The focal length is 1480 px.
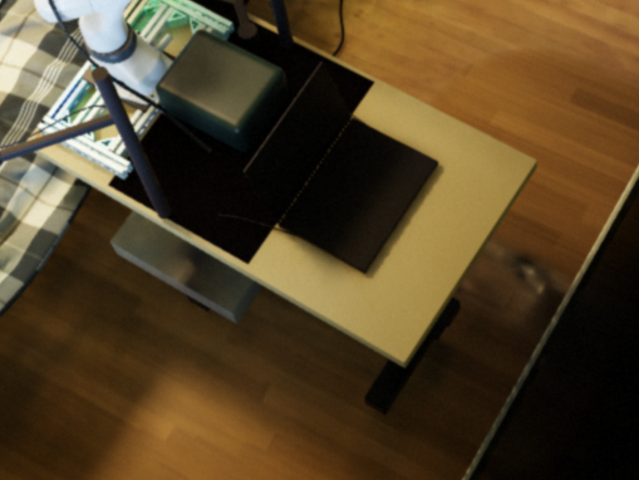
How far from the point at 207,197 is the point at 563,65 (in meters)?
1.410

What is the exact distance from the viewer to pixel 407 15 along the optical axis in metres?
4.656

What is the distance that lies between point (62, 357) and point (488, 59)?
5.190 ft

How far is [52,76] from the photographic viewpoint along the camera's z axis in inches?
155.58

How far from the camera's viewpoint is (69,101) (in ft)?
12.347

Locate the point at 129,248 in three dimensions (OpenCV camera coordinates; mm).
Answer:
(-539, 23, 4178)

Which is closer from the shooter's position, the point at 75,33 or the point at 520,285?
the point at 75,33

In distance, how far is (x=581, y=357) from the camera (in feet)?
13.591

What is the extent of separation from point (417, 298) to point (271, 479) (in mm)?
877

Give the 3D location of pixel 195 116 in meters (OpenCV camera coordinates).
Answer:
(-0.308, -0.307, 3.648)

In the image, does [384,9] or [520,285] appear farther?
[384,9]

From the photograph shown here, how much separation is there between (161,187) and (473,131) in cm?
78.9

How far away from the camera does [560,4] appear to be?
4.615 meters

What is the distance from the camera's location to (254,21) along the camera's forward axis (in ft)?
12.621

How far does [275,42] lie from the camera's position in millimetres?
3815

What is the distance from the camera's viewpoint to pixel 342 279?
11.570ft

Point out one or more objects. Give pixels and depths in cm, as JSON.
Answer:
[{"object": "dark rounded box", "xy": [231, 107], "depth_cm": 360.6}, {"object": "laptop", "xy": [372, 197], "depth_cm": 358.6}]

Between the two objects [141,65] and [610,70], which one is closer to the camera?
[141,65]
